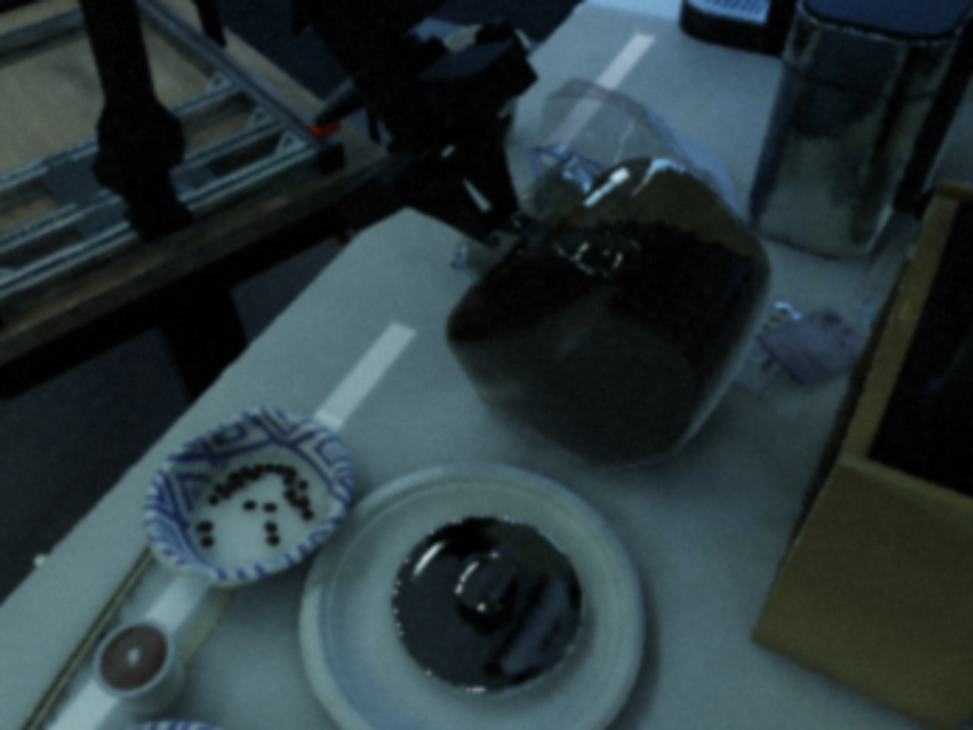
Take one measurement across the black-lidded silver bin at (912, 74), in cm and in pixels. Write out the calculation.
True size ≈ 16.1 cm
Opposite edges: (788, 41), (959, 117)
Size in pixels = √((959 - 788)² + (117 - 41)²) = 187 px
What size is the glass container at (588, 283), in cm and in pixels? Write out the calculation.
True size ≈ 22.3 cm
Opposite edges: (503, 416), (720, 199)
Size in pixels = √((720 - 503)² + (416 - 199)²) = 307 px
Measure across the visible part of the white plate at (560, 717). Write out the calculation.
True size ≈ 22.3 cm
Opposite edges: (299, 625), (643, 625)
Size in pixels = 643 - 299 = 344 px
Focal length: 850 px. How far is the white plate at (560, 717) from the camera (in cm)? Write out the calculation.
Depth = focal length · true size / size in pixels = 850 · 22.3 / 344 = 55.1 cm
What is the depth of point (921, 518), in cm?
40.5
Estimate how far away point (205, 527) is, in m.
0.633
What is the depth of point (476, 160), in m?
0.635
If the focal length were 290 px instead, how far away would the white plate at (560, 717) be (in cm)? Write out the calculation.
Depth = focal length · true size / size in pixels = 290 · 22.3 / 344 = 18.8 cm
